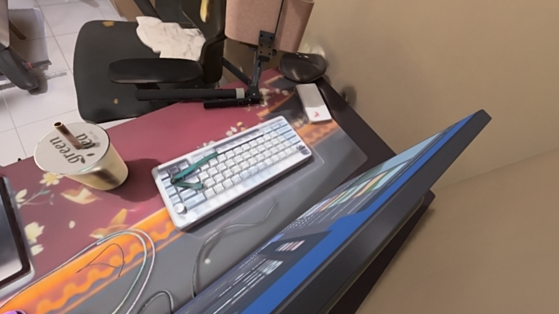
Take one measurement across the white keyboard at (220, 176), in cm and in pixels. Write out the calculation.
Physical size: about 30.9 cm
Edge pixels: (164, 201), (302, 141)
Size in pixels = sqrt((302 - 164)^2 + (201 - 141)^2) = 150 px
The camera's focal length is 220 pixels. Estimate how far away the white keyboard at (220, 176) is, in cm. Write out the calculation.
Distance = focal length * physical size / size in pixels = 220 * 30.9 / 150 = 45.3 cm
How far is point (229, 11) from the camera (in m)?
0.372
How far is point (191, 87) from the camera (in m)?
0.880
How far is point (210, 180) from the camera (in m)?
0.423
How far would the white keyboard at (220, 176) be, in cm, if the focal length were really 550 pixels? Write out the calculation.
Distance = focal length * physical size / size in pixels = 550 * 30.9 / 150 = 113.3 cm
